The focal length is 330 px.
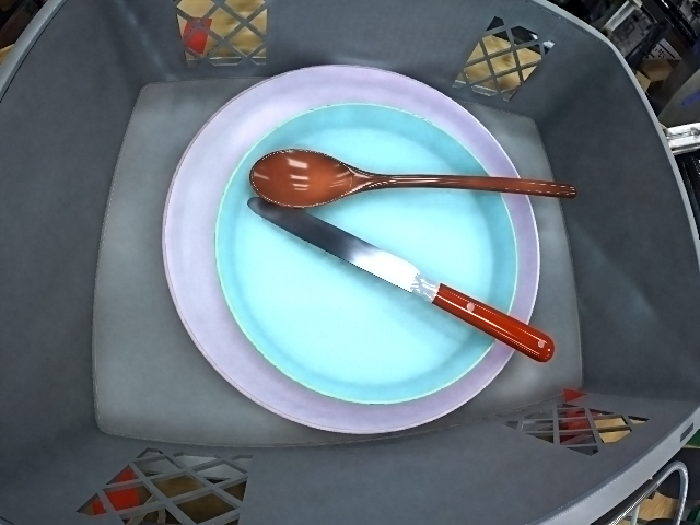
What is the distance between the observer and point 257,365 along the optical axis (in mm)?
170

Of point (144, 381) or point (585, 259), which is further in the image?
point (585, 259)

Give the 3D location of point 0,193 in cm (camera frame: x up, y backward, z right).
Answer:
(2.9, -7.8, -14.7)

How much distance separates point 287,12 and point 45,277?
0.680 ft

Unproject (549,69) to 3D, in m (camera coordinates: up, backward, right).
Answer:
(0.160, -0.202, 0.165)

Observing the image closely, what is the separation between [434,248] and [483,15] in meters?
0.167

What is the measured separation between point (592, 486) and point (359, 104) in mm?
239

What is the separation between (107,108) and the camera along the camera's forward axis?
0.515 feet

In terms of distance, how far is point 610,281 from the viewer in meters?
0.194

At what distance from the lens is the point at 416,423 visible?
161 mm

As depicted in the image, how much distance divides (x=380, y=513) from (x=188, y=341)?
0.135 meters

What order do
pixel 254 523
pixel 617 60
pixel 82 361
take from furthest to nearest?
pixel 617 60, pixel 82 361, pixel 254 523

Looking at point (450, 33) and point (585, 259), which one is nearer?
point (450, 33)

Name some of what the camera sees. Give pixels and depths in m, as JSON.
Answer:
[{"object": "knife", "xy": [513, 330], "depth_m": 0.169}]

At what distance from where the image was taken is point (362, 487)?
0.376 ft

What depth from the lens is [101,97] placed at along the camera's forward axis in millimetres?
146

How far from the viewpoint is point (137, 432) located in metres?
0.148

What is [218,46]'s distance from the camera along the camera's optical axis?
0.596 ft
